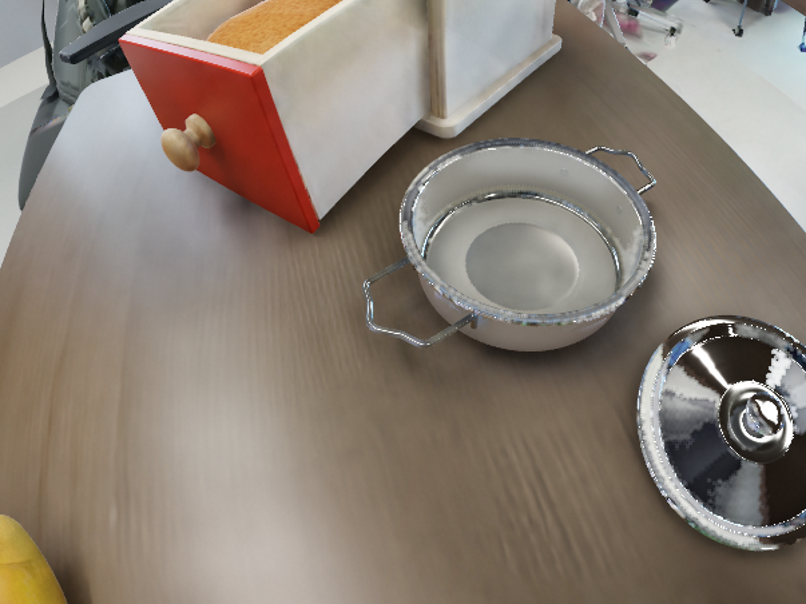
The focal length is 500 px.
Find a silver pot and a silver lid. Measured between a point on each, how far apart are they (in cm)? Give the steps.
Silver pot: at (483, 219), depth ≈ 22.8 cm
Silver lid: at (766, 414), depth ≈ 15.1 cm
Gap in the image plane ≈ 12.4 cm
Depth gap = 22.8 − 15.1 = 7.7 cm
Straight-line distance = √(gap in the image plane² + depth gap²) = √(12.4² + 7.7²) = 14.6 cm
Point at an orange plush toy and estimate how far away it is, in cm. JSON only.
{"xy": [10, 589], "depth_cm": 9.1}
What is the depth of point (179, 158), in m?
0.19
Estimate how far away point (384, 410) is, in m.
0.17
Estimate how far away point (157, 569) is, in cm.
12.9
